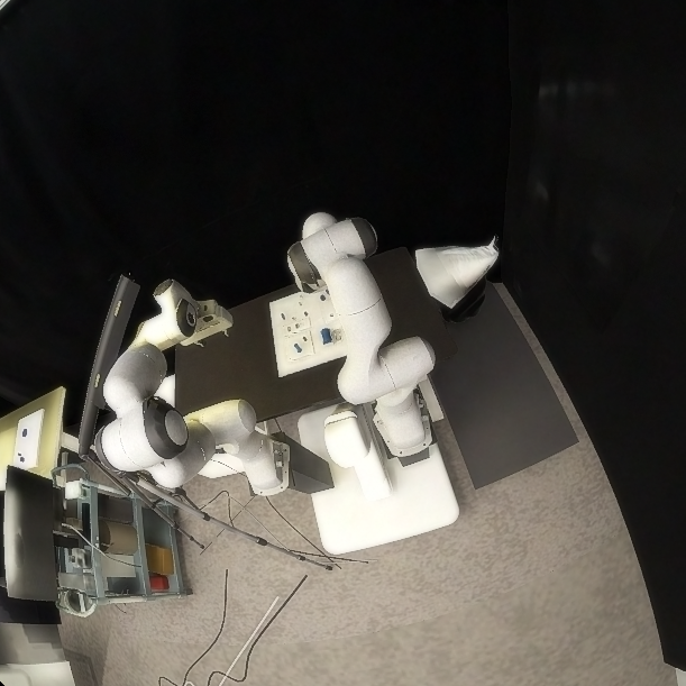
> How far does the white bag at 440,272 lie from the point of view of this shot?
165 centimetres
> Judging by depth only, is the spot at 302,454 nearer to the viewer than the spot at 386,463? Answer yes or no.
yes
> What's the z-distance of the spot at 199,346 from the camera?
153 centimetres
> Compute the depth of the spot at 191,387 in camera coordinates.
142 centimetres
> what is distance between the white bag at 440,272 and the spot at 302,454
107 centimetres
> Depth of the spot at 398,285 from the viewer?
142 centimetres
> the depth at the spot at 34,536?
94 centimetres
